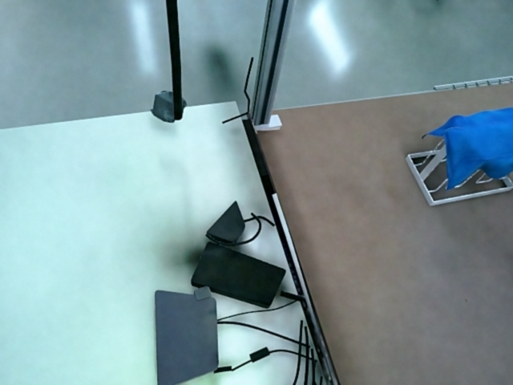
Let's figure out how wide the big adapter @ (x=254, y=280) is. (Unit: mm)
The real-world width of the big adapter @ (x=254, y=280) is close to 85 mm.

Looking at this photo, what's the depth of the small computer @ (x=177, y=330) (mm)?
The small computer @ (x=177, y=330) appears at a camera distance of 682 mm.

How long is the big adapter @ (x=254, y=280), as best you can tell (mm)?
Tip to tip, the big adapter @ (x=254, y=280) measures about 157 mm.

